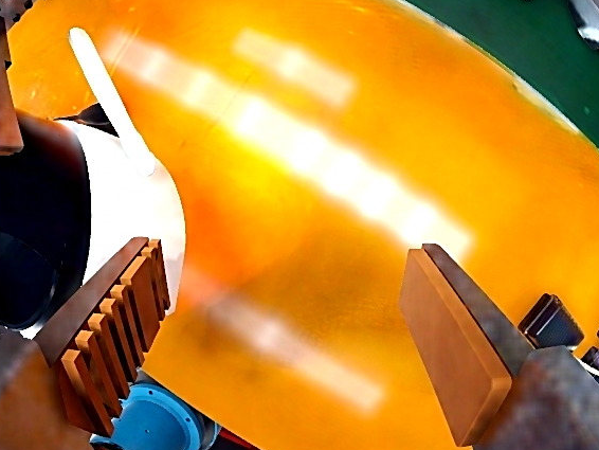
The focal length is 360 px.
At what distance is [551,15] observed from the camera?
0.253 meters

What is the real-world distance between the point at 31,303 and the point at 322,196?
21.6cm

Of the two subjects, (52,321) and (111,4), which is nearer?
(52,321)

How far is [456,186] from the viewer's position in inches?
10.56

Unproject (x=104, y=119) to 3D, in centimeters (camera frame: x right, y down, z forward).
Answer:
(-18.1, -10.1, 28.7)

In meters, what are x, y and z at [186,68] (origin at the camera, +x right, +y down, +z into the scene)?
(-0.099, -0.141, 0.286)

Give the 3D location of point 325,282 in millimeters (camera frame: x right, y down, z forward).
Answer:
(21, 46, 286)

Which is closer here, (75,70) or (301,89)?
(301,89)

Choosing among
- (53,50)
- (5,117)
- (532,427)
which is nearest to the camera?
(532,427)

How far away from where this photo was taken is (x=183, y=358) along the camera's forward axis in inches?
12.03

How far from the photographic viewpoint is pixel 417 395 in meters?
0.283

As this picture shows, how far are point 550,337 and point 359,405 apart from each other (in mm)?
180

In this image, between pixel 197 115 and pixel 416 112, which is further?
pixel 197 115

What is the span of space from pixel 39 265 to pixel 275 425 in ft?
0.854

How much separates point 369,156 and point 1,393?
27.5 cm

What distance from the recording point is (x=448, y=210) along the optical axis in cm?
27.0

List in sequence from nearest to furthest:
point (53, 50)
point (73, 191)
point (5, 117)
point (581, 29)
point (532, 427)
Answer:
point (532, 427) → point (5, 117) → point (73, 191) → point (581, 29) → point (53, 50)

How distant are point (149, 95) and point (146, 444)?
0.370 meters

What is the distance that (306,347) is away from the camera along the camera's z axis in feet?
0.955

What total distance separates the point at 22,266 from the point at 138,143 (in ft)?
0.279

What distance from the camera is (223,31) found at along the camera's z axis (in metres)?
0.280

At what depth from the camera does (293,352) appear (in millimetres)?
293

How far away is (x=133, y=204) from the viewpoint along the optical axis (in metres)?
0.146
